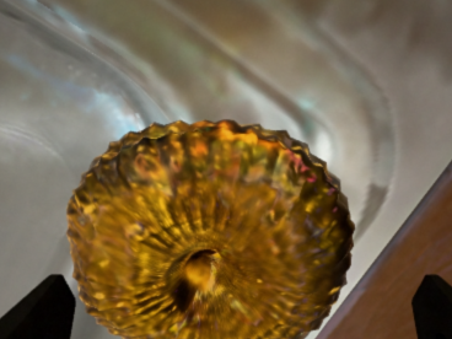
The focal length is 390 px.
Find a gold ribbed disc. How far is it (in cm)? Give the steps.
Position in the image: (268, 247)
Opposite edges: (70, 246), (352, 239)
Span in the image = √((352 − 70)² + (246 − 239)²) = 282 px
Actual span ≈ 8.0 cm
Distance from the camera = focal length × actual span / span in the image = 390 × 8.0 / 282 = 11.1 cm
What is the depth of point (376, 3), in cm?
11.7
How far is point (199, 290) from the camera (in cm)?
12.3
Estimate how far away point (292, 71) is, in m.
0.13
